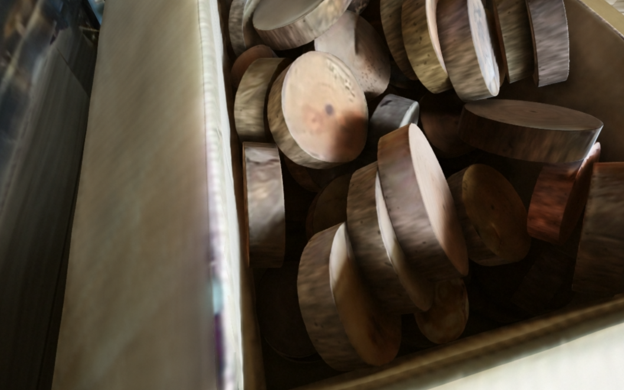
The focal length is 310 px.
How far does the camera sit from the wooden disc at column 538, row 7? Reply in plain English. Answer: The depth is 0.188 meters.
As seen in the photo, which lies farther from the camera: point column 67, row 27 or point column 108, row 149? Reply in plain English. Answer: Farther: point column 67, row 27
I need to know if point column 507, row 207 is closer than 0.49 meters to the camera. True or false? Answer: true
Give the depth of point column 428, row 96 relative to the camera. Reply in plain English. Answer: About 0.239 meters from the camera.
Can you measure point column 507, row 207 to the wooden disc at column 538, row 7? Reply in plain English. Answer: 0.130 meters or so.
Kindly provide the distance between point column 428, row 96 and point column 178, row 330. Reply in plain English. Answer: It comes to 0.231 meters.
